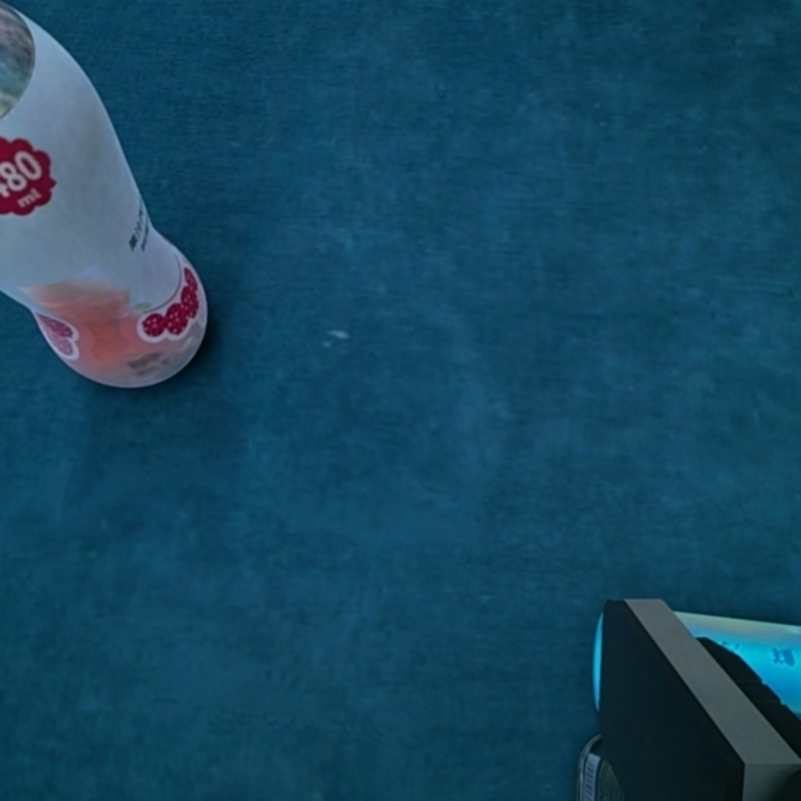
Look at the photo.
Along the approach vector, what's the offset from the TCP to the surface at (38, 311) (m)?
0.162m or so.
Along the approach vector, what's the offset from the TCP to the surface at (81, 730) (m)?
0.169m or so.
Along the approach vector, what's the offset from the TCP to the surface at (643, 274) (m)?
0.264m or so.
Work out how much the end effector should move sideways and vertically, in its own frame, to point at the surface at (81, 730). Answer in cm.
The alignment correction needed for the surface at (81, 730) in the gripper's frame is 11.4cm to the left and 12.3cm down.
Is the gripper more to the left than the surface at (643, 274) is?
yes
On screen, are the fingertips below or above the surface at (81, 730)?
The fingertips appear above the surface at (81, 730) in the 2D image.
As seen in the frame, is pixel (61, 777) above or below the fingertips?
In the frame, pixel (61, 777) is below the fingertips.
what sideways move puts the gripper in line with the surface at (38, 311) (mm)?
115mm to the left, roughly.
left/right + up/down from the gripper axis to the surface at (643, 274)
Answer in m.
It's 0.136m to the right and 0.061m up in the gripper's frame.
